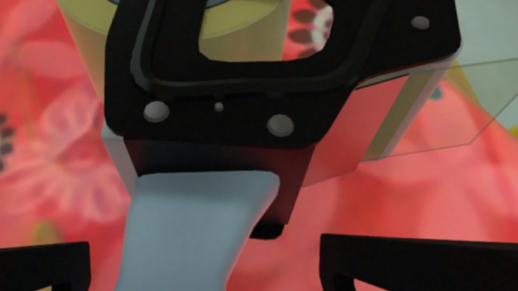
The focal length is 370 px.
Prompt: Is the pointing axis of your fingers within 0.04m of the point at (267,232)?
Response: Yep.

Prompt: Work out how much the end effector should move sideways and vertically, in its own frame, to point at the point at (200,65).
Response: Left: 0.001m, up: 0.061m.

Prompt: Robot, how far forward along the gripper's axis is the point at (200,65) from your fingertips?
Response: 0.007m.

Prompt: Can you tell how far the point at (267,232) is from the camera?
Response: 0.154m.

